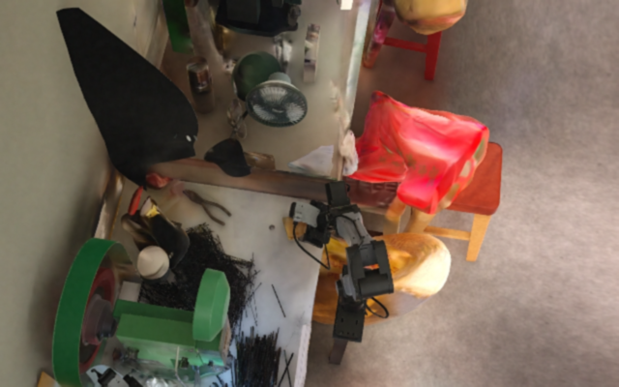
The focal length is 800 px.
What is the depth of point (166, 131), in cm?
203.1
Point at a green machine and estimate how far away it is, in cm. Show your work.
Pixel: (182, 335)
Opposite edges: (57, 312), (227, 312)
Size in the image = 227 − 57 = 170 px
True size ≈ 35.6 cm
Depth = focal length × true size ÷ size in the image = 800 × 35.6 ÷ 170 = 167.5 cm
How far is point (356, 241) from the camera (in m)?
1.87
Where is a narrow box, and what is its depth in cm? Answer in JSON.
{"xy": [312, 68], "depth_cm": 241.0}
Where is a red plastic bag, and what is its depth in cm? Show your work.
Pixel: (413, 156)
Opposite edges: (362, 134), (473, 174)
Size in the image = √((473 − 362)² + (174 − 134)²) = 118 px
True size ≈ 38.6 cm
Depth = focal length × true size ÷ size in the image = 800 × 38.6 ÷ 118 = 261.7 cm
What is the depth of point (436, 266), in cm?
272.4
